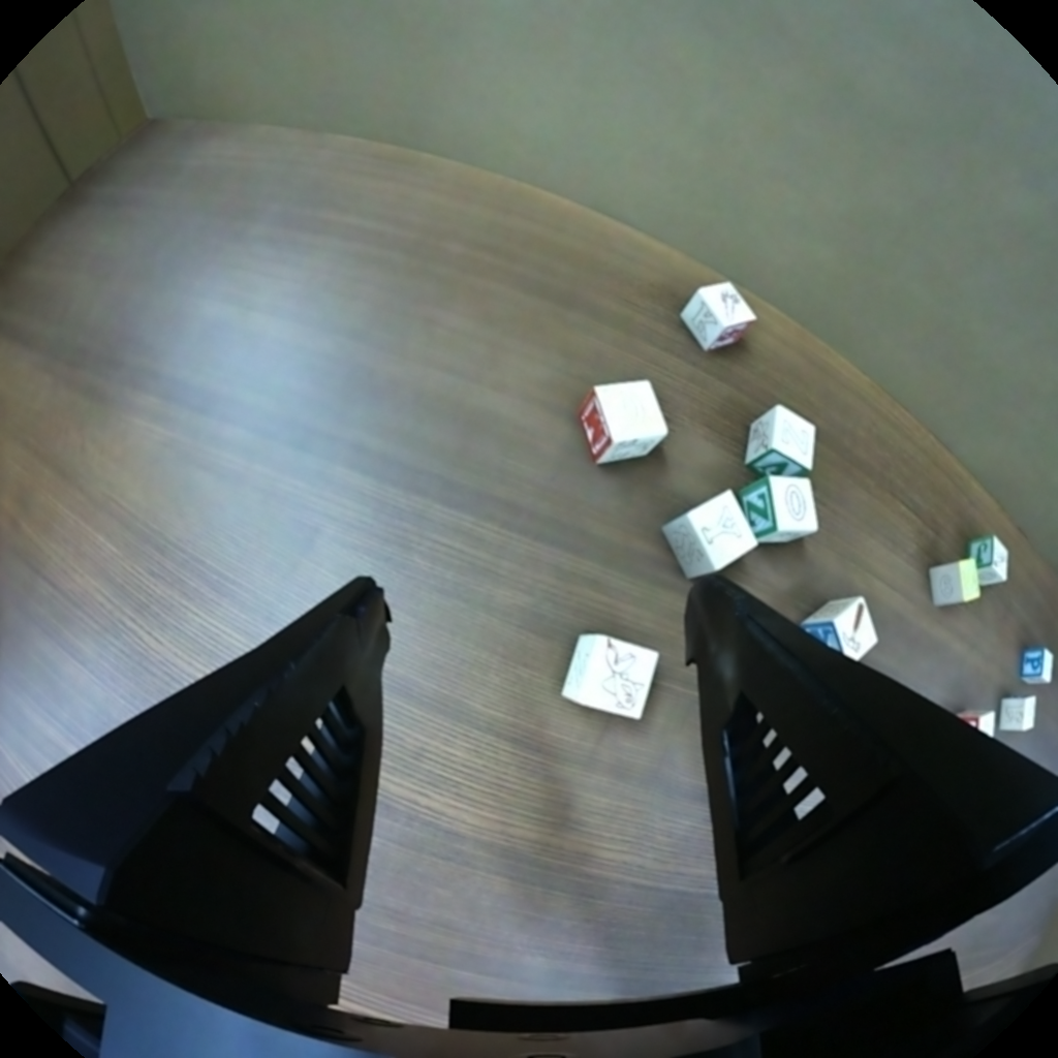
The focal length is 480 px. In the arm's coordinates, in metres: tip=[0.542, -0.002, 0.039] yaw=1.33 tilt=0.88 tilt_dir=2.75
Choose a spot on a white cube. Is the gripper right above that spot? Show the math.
White cube: pixel (621, 408)
Where the gripper would land: (488, 620)
Offset right in the picture ≈ 0.059 m
Offset up in the picture ≈ 0.097 m
Picture right, in the arm's axes = (cos(yaw), sin(yaw)) = (cos(1.33), sin(1.33)) = (0.238, 0.971)
Picture up, in the arm's axes = (-sin(yaw), cos(yaw)) = (-0.971, 0.238)
Move = offset right · picture right + offset up · picture up = 0.059 · (0.238, 0.971) + 0.097 · (-0.971, 0.238) = (-0.080, 0.080) m
New position = tip + move = (0.542, -0.002) + (-0.080, 0.080) = (0.462, 0.078) m
Distance to move = √((-0.080)² + 0.080²) = 0.113 m
Lined up (within 0.02 m)? 0.113 ≥ 0.02, so no
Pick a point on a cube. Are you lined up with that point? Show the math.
Cube: pixel (708, 549)
Where the gripper would land: (488, 620)
Offset right in the picture ≈ 0.098 m
Offset up in the picture ≈ 0.030 m
Picture right, in the arm's axes = (cos(yaw), sin(yaw)) = (cos(1.33), sin(1.33)) = (0.238, 0.971)
Picture up, in the arm's axes = (-sin(yaw), cos(yaw)) = (-0.971, 0.238)
Move = offset right · picture right + offset up · picture up = 0.098 · (0.238, 0.971) + 0.030 · (-0.971, 0.238) = (-0.006, 0.102) m
New position = tip + move = (0.542, -0.002) + (-0.006, 0.102) = (0.536, 0.100) m
Distance to move = √((-0.006)² + 0.102²) = 0.102 m
Lined up (within 0.02 m)? 0.102 ≥ 0.02, so no
